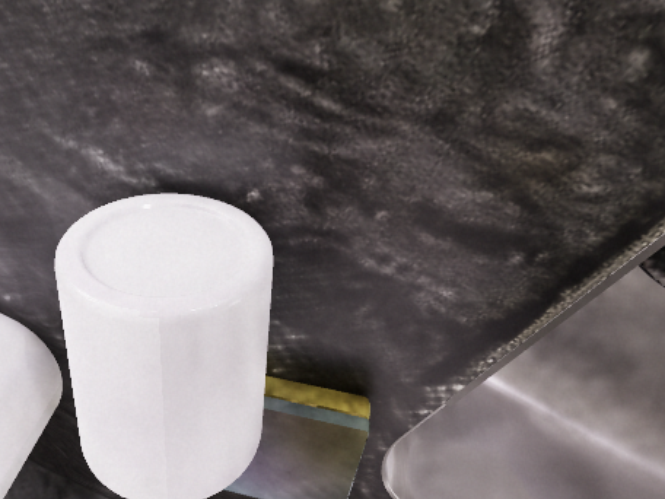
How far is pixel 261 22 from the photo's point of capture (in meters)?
0.154

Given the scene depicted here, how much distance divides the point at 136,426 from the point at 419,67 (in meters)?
0.134

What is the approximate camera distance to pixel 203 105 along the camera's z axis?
16.9cm

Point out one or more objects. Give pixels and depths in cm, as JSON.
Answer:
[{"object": "white mug", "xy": [184, 391], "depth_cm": 14.9}]

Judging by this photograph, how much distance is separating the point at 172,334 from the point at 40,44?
10.6 centimetres

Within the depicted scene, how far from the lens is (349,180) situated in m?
0.181

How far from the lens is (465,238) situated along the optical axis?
191 mm

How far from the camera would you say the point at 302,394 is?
0.756 feet

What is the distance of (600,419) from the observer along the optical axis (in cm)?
43.0

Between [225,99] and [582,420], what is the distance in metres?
0.372

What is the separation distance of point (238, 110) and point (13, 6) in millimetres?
78

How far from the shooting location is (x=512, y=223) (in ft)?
0.614

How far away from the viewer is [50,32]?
157 mm

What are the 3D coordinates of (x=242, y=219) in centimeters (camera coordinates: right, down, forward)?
(-3.2, -1.0, 17.5)

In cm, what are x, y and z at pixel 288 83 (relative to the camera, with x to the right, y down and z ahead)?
(-1.6, -5.0, 16.4)
